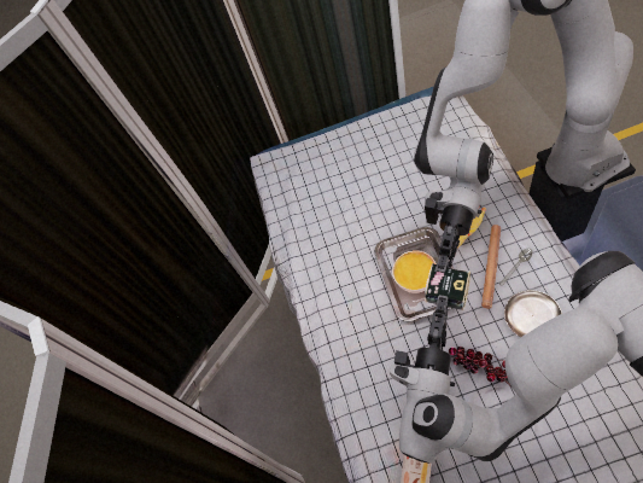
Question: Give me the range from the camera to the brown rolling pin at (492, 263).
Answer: About 1381mm.

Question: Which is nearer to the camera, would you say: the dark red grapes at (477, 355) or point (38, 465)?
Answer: Point (38, 465).

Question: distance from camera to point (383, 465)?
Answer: About 1208mm.

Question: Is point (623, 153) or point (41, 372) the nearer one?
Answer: Point (41, 372).

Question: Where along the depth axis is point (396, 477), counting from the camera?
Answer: About 1191mm.

